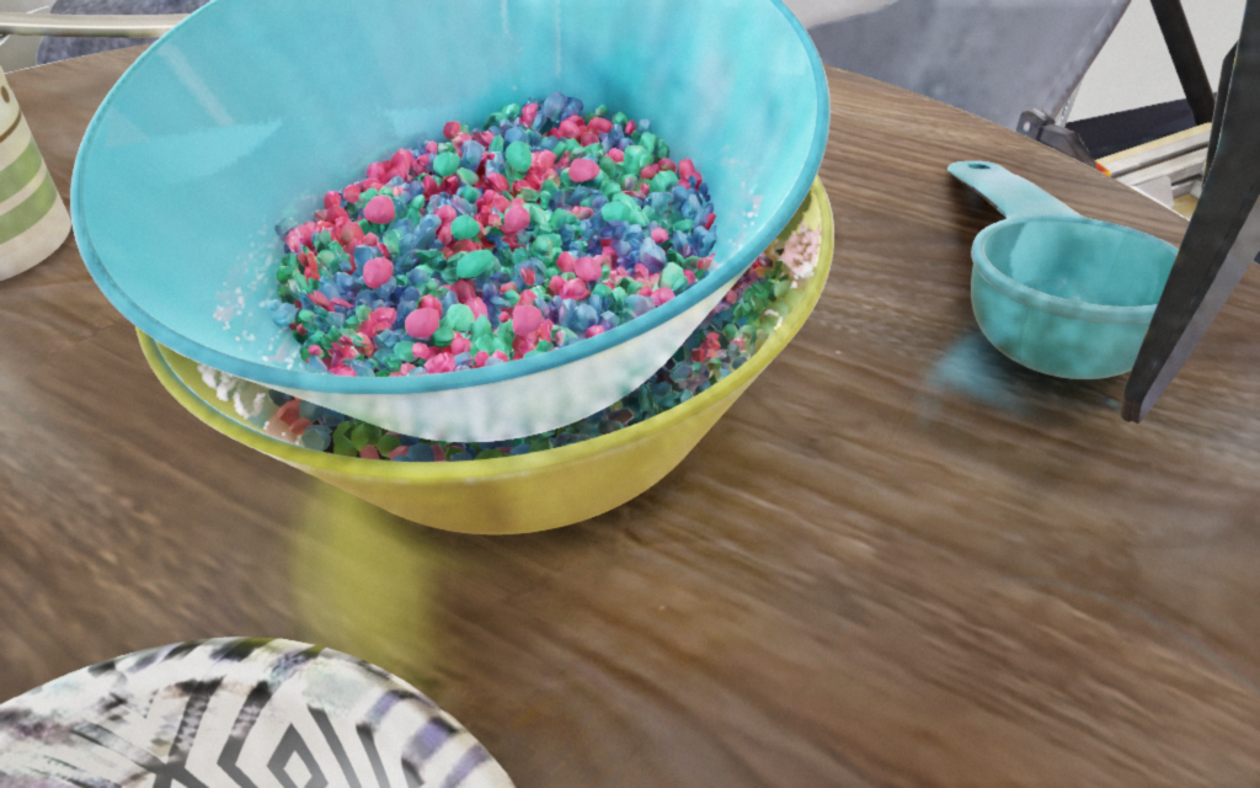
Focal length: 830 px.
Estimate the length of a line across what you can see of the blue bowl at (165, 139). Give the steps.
Actual span ~ 15.4 cm
Edges: (71, 221), (789, 221)
Span in pixels = 789 - 71 = 718 px
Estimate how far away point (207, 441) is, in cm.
25.5
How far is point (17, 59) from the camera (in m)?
1.350
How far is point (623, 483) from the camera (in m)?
0.195
